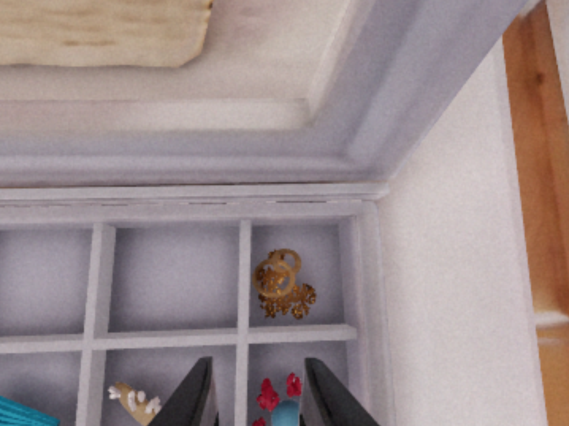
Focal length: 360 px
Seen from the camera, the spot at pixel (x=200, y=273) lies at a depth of 5.7 inches.
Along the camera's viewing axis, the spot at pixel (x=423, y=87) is 4.0 inches out.
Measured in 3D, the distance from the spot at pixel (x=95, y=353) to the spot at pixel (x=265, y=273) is 2.8 inches.
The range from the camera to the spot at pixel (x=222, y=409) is 5.4 inches.
